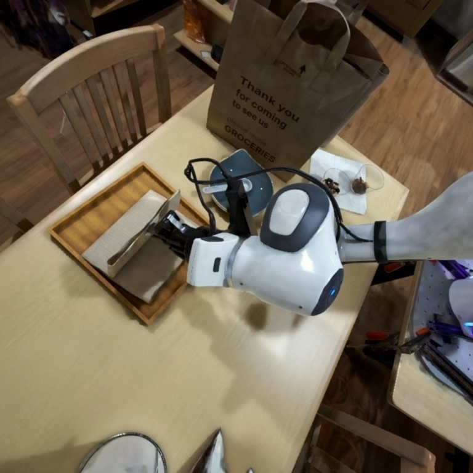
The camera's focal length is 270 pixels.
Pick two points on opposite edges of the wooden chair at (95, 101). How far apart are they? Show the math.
Real size ≈ 47.2 cm
Opposite edges: (38, 147), (165, 46)
Size in the image = √((165 - 38)² + (147 - 46)²) = 162 px
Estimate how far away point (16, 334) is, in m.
0.516
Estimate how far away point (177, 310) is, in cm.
60.7
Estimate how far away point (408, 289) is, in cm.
175.9
